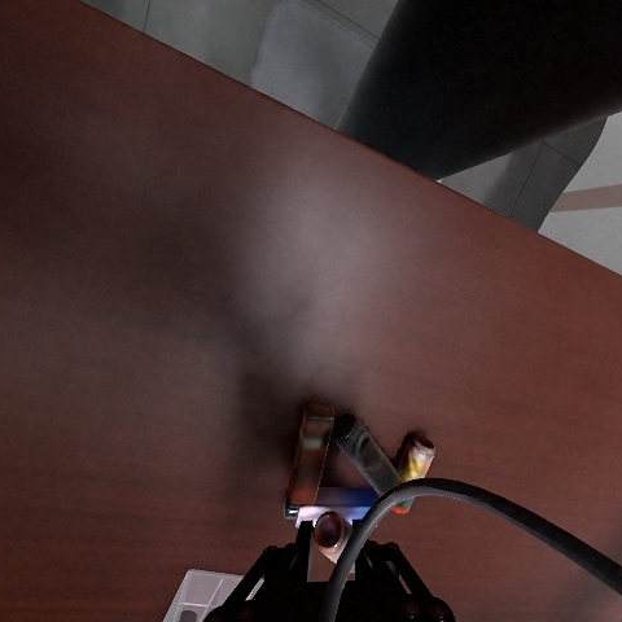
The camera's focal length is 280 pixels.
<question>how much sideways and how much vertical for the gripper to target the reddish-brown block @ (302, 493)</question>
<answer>Move the gripper 0.9 inches to the left and 0.2 inches up.</answer>
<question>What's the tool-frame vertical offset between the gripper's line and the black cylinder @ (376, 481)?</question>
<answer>Nudge it 0.4 inches up.</answer>
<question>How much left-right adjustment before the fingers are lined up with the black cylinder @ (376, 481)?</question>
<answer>That's 1.2 inches to the right.</answer>
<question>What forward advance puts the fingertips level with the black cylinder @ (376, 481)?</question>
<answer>1.7 inches in the pointing direction.</answer>
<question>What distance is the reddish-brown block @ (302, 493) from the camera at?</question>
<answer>Close to 8.0 inches.</answer>
